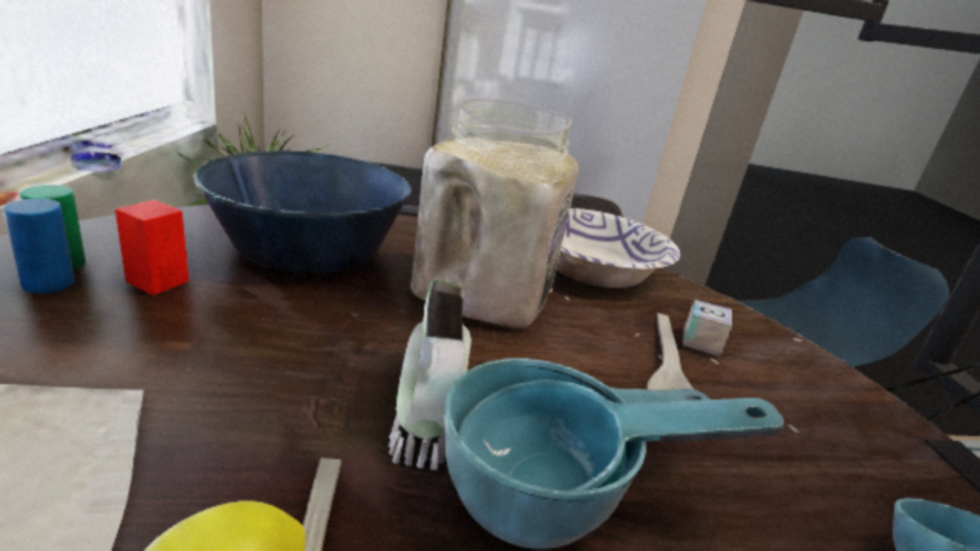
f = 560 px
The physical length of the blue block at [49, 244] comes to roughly 2.5 in.
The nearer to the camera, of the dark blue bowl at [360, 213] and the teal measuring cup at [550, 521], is the teal measuring cup.
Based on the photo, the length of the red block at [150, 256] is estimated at 2.5 in.
